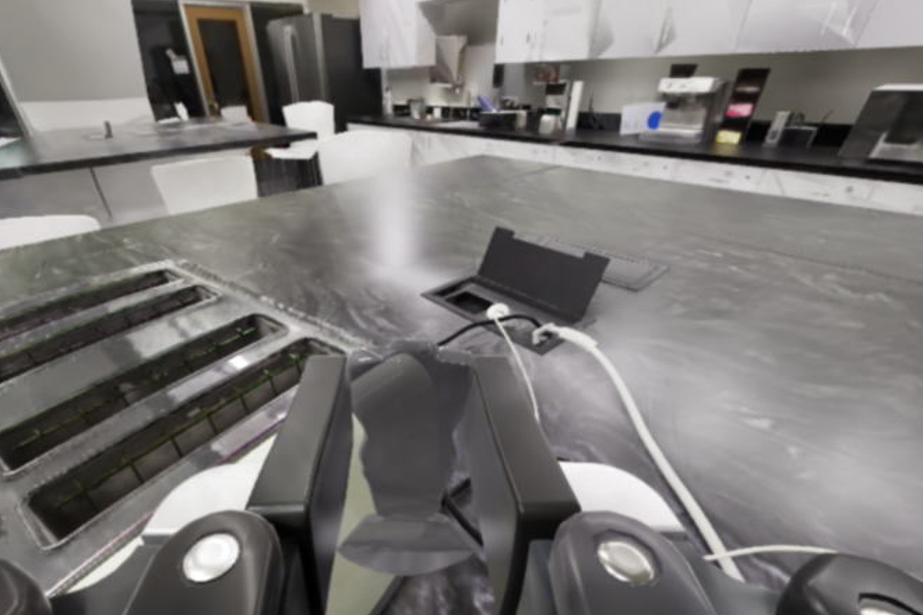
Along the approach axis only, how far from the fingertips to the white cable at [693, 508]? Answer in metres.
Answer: 0.158 metres
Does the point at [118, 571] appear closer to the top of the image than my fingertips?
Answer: no
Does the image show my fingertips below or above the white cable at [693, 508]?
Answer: above
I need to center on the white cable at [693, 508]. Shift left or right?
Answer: right
